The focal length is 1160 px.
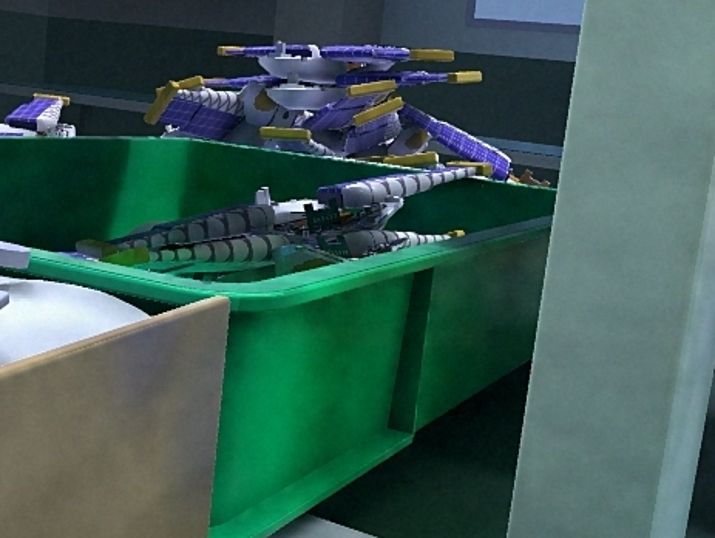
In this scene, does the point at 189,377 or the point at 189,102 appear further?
the point at 189,102

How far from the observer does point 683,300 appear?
10.93 inches

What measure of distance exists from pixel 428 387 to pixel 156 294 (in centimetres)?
19.9

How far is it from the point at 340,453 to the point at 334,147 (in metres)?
0.666

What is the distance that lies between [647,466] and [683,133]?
80 mm

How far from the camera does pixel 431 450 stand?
19.39 inches

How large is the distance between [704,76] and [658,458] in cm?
9.1

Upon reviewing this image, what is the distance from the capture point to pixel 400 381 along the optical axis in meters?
0.436

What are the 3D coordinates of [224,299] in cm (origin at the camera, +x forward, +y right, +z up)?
(26.6, -3.1, -0.7)

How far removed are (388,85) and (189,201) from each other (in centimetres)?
18.4

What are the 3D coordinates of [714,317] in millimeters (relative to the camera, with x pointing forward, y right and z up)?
(299, 91, -12)

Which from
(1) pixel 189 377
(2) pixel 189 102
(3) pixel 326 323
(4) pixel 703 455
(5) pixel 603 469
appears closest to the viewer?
(1) pixel 189 377

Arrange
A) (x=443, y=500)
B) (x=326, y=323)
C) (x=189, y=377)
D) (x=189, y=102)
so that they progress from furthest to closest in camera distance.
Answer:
1. (x=189, y=102)
2. (x=443, y=500)
3. (x=326, y=323)
4. (x=189, y=377)

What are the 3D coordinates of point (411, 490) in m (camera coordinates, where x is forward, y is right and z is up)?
(0.440, 0.020, -0.084)

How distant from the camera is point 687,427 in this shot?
297 millimetres

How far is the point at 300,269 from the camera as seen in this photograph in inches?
25.00

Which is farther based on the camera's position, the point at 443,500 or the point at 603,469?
the point at 443,500

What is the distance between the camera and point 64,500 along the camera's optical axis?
0.208 meters

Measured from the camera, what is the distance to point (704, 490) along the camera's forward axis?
1.585 feet

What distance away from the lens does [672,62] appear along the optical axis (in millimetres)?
275

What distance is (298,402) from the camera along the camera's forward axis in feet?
1.173

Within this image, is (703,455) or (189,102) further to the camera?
(189,102)

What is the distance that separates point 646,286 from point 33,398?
153mm
